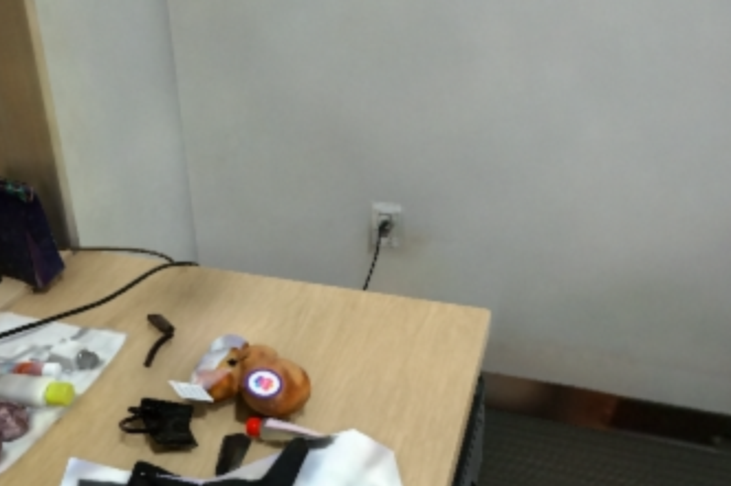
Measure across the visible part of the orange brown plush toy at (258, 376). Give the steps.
True span ≈ 11.7 cm
Edges: (198, 365), (310, 386)
Span in the image = √((310 − 198)² + (386 − 365)²) = 114 px
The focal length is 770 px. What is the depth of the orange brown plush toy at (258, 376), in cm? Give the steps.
Depth = focal length × true span ÷ span in the image = 770 × 11.7 ÷ 114 = 79.0 cm
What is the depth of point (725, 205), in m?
1.461
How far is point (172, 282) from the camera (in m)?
1.003
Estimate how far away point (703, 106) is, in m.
1.408
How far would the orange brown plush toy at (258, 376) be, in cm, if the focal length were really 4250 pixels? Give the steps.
Depth = focal length × true span ÷ span in the image = 4250 × 11.7 ÷ 114 = 436.2 cm
